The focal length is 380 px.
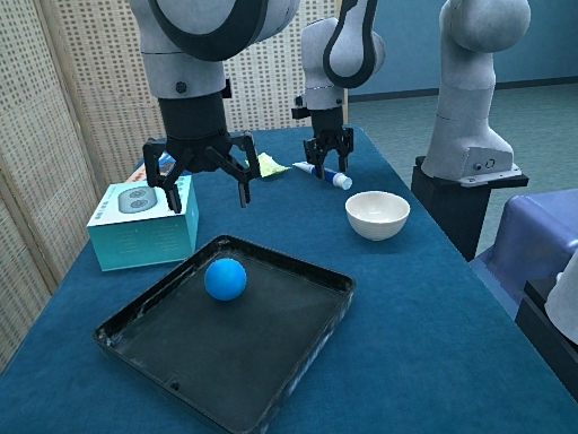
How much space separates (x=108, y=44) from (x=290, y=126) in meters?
0.675

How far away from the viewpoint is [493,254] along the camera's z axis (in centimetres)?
84.8

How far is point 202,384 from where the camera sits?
47.2 centimetres

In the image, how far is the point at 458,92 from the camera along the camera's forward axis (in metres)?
0.796

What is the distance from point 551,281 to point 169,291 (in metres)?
0.596

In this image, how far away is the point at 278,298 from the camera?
59.4 centimetres

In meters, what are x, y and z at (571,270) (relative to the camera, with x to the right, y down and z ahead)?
(0.373, 0.071, 0.496)

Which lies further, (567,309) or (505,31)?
(505,31)

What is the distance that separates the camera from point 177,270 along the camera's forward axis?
0.625 metres

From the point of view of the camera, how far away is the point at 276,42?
129.7 centimetres

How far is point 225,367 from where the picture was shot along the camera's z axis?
1.610 ft

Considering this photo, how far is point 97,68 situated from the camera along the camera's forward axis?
127.8 cm

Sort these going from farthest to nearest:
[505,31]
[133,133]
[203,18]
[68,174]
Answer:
[133,133] → [68,174] → [505,31] → [203,18]

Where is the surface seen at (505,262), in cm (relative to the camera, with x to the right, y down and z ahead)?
(46.6, 9.9, 81.0)

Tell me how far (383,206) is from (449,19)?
1.340 feet

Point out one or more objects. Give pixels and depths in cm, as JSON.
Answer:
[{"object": "blue ball", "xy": [219, 286], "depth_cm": 56.2}, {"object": "black baking tray", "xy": [171, 344], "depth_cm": 52.9}, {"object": "white bowl", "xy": [385, 209], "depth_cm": 76.1}]

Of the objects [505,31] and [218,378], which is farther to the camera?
[505,31]

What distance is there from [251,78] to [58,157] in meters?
0.692
